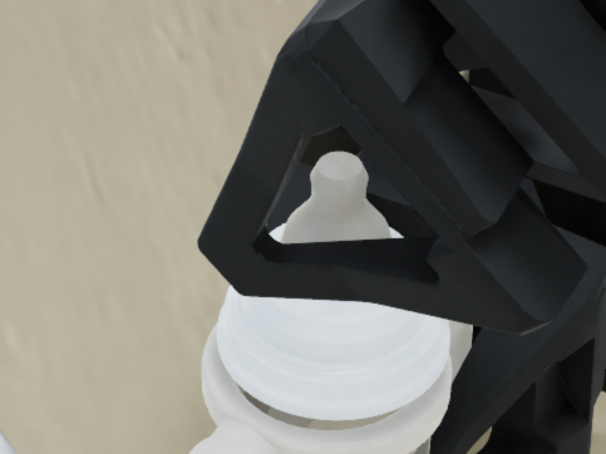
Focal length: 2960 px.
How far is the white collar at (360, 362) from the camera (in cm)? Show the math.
Physical size ≈ 4.9 cm
Edge pixels: (218, 345), (440, 373)
Size in the image = √((440 - 218)² + (373 - 345)²) = 224 px
Depth = focal length · physical size / size in the image = 2960 · 4.9 / 224 = 64.8 cm
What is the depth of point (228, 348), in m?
0.648
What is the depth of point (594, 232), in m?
0.713
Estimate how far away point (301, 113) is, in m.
0.512
